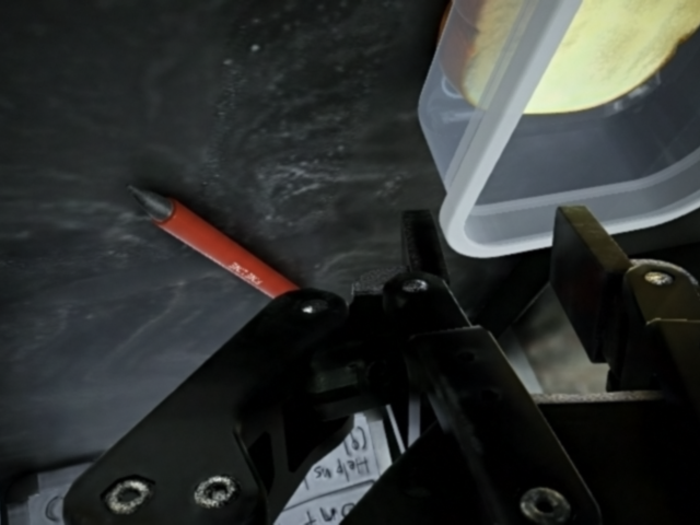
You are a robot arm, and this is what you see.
**Question:** Estimate depth: the surface at (363, 76).
**Answer:** 247 mm.

**Question:** From where this photo was taken, how far away is the surface at (388, 483)?
**Answer:** 84 mm.

**Question:** Check: the surface at (645, 303) nearer than 50 mm to camera?
**Answer:** No.

**Question:** Could you check if the red marker at (249, 268) is closer to the camera than 160 mm?
**Answer:** No.

**Question:** Compute the depth of the surface at (467, 363) in camera coordinates.
**Answer:** 94 mm.

